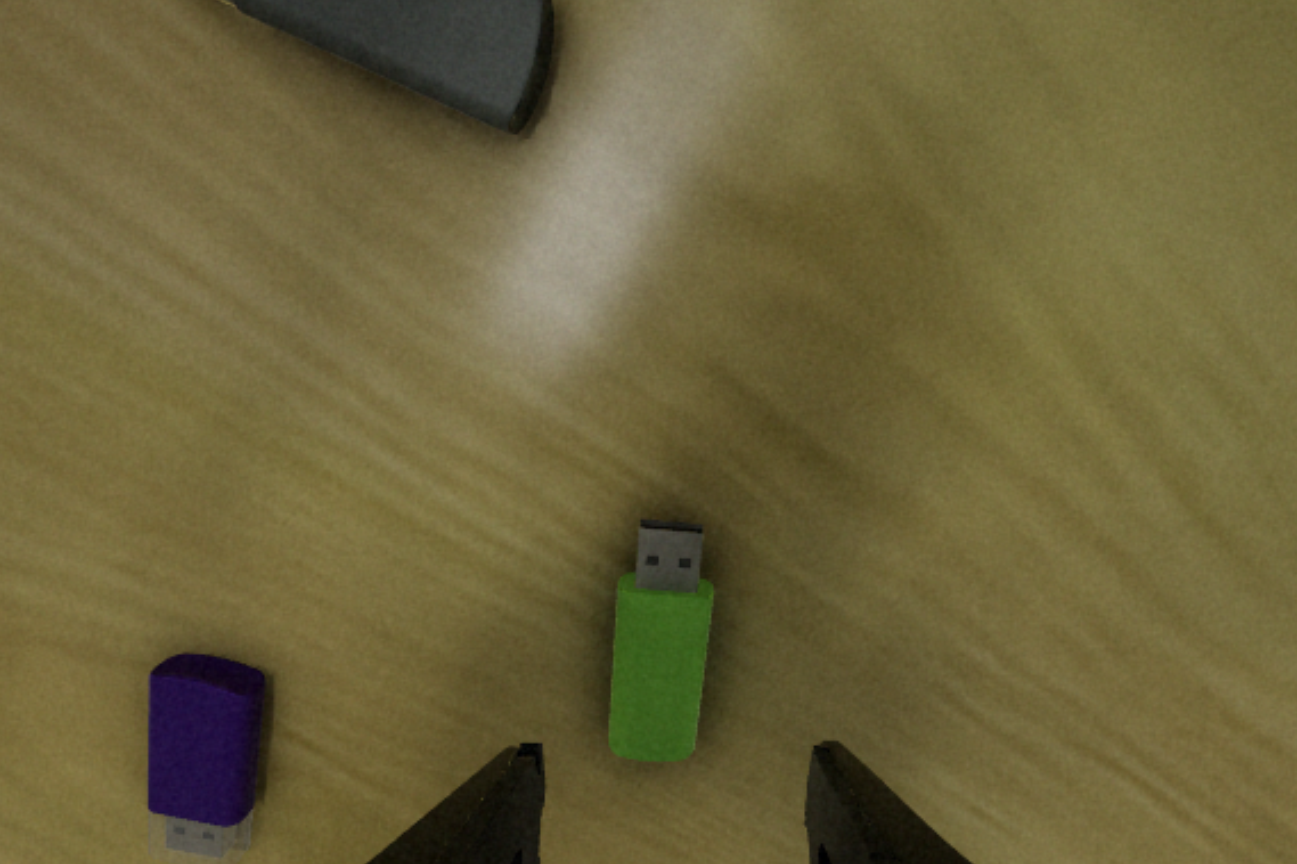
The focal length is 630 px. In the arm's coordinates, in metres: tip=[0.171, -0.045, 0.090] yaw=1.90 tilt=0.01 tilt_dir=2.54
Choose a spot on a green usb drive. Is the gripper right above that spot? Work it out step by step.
Green usb drive: at (650, 639)
Going straight down, the gripper lands at: (678, 659)
Error right in the picture ≈ -0.005 m
Error up in the picture ≈ 0.005 m
Picture right, in the arm's axes = (cos(yaw), sin(yaw)) = (cos(1.90), sin(1.90)) = (-0.323, 0.946)
Picture up, in the arm's axes = (-sin(yaw), cos(yaw)) = (-0.946, -0.323)
Move = error right × picture right + error up × picture up = -0.005 × (-0.323, 0.946) + 0.005 × (-0.946, -0.323) = (-0.003, -0.006) m
Target = tip + move = (0.171, -0.045) + (-0.003, -0.006) = (0.168, -0.051) m
Distance to move = √((-0.003)² + (-0.006)²) = 0.007 m
Lined up (within 0.02 m)? 0.007 < 0.02, so yes
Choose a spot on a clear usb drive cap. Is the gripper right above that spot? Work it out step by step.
Clear usb drive cap: at (165, 830)
Going straight down, the gripper lands at: (678, 659)
Error right in the picture ≈ -0.111 m
Error up in the picture ≈ -0.044 m
Picture right, in the arm's axes = (cos(yaw), sin(yaw)) = (cos(1.90), sin(1.90)) = (-0.323, 0.946)
Picture up, in the arm's axes = (-sin(yaw), cos(yaw)) = (-0.946, -0.323)
Move = error right × picture right + error up × picture up = -0.111 × (-0.323, 0.946) + (-0.044) × (-0.946, -0.323) = (0.077, -0.091) m
Target = tip + move = (0.171, -0.045) + (0.077, -0.091) = (0.248, -0.136) m
Distance to move = √(0.077² + (-0.091)²) = 0.119 m
Lined up (within 0.02 m)? 0.119 ≥ 0.02, so no
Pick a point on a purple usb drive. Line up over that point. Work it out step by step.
Purple usb drive: at (185, 755)
Going straight down, the gripper lands at: (678, 659)
Error right in the picture ≈ -0.101 m
Error up in the picture ≈ -0.024 m
Picture right, in the arm's axes = (cos(yaw), sin(yaw)) = (cos(1.90), sin(1.90)) = (-0.323, 0.946)
Picture up, in the arm's axes = (-sin(yaw), cos(yaw)) = (-0.946, -0.323)
Move = error right × picture right + error up × picture up = -0.101 × (-0.323, 0.946) + (-0.024) × (-0.946, -0.323) = (0.055, -0.088) m
Target = tip + move = (0.171, -0.045) + (0.055, -0.088) = (0.226, -0.133) m
Distance to move = √(0.055² + (-0.088)²) = 0.104 m
Already lined up (within 0.02 m)? 0.104 ≥ 0.02, so no
